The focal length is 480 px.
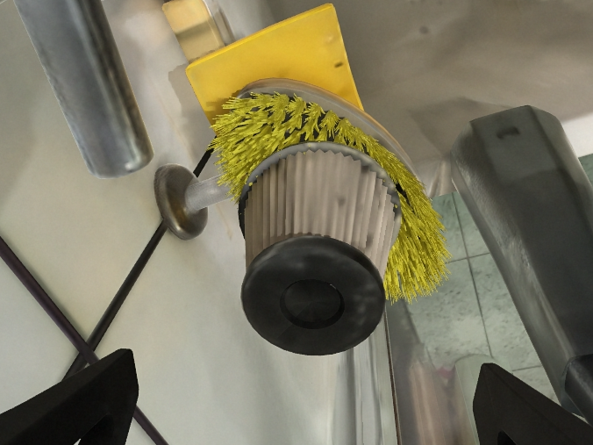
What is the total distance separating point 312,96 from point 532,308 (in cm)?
18.8

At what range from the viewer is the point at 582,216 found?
11.82 inches

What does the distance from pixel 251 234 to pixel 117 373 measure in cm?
8.3

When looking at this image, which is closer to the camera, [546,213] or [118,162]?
[118,162]

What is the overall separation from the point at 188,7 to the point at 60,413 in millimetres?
302

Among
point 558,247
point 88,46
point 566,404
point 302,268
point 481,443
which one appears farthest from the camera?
point 558,247

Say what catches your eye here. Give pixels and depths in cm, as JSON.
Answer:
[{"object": "yellowish soap bar", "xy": [194, 15], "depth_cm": 32.5}, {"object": "yellow bristled scrub brush", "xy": [294, 119], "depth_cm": 19.8}, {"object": "pleated filter", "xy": [332, 191], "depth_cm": 17.3}]

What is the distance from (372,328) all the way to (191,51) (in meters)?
0.255

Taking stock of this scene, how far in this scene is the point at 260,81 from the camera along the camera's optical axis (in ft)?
0.706

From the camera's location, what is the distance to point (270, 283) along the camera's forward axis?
0.513ft

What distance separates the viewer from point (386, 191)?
7.67 inches

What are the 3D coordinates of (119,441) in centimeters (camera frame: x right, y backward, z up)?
(-3.9, -10.4, -4.9)

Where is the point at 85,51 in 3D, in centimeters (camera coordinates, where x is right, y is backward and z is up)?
(-3.5, -7.9, 2.8)

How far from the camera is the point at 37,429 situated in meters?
0.074

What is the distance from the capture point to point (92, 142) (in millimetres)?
86

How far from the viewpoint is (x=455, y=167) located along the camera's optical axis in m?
0.383

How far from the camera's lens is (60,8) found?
7.5 centimetres

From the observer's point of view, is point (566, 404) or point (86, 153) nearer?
point (86, 153)
